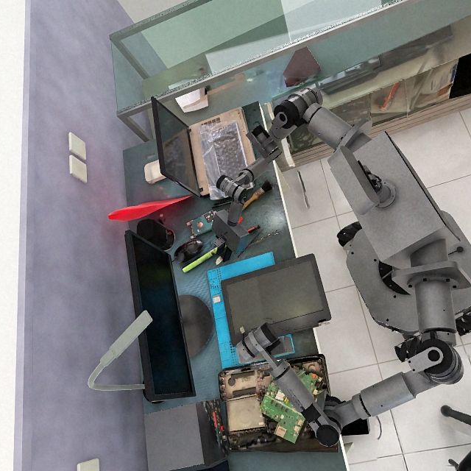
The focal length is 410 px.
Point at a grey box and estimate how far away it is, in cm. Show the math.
Pixel: (195, 422)
Edge pixels: (145, 440), (224, 430)
Apparent size = √((224 - 145)² + (440 - 430)²) = 80 px
Actual size ≈ 24.5 cm
Depth = focal length · actual size / apparent size = 410 · 24.5 / 80 = 125.6 cm
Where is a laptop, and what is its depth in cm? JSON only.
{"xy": [171, 130], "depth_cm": 161.9}
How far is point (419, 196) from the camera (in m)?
0.962
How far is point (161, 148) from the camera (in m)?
1.500
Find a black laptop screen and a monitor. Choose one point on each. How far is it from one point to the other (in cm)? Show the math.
Black laptop screen: pixel (276, 294), depth ≈ 145.0 cm
Monitor: pixel (189, 334), depth ≈ 148.4 cm
Offset in the image plane ≈ 34.8 cm
Depth offset = 148.4 - 145.0 = 3.4 cm
Straight-line distance = √(offset in the image plane² + depth offset²) = √(34.8² + 3.4²) = 35.0 cm
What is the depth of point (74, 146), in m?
1.507
